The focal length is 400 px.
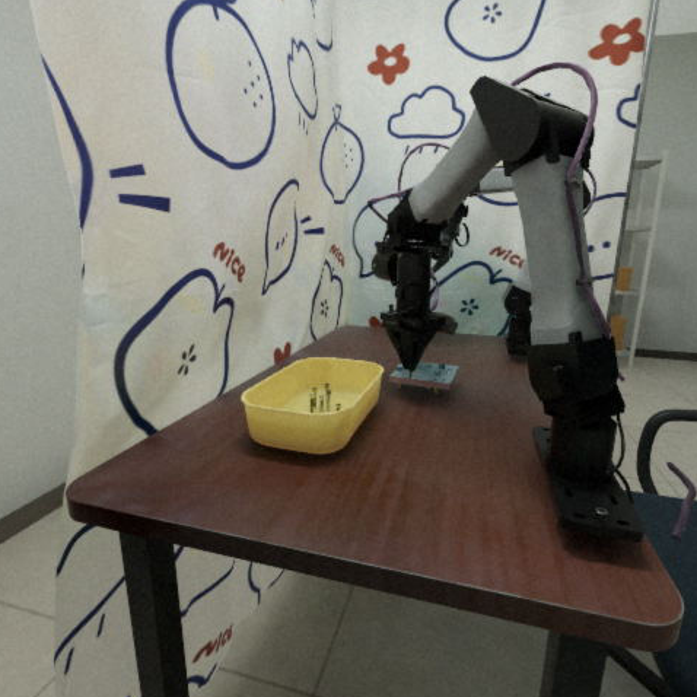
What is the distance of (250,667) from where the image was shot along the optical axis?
1016 millimetres

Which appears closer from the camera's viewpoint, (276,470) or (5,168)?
(276,470)

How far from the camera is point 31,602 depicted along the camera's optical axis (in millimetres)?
1221

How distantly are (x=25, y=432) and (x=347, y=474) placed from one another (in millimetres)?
1516

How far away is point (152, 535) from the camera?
41.8 cm

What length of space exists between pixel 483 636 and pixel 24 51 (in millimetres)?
2257

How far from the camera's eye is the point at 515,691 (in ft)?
3.040

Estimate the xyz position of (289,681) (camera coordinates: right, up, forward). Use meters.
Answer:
(-0.131, -0.781, 0.978)

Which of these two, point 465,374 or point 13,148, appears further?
point 13,148

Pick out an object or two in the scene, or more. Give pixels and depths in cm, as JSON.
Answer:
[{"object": "silver mounting board", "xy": [446, 375], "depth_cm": 71.7}]

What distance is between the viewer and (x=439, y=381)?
69.0 cm

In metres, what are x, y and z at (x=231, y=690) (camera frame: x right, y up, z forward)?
(-0.262, -0.783, 0.967)

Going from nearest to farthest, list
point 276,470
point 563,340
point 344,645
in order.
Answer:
point 563,340, point 276,470, point 344,645

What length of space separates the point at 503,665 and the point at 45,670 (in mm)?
1103

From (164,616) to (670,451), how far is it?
7.830 ft

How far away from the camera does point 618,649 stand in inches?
36.16

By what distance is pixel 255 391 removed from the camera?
58.3 cm

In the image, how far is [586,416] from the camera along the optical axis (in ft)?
1.259
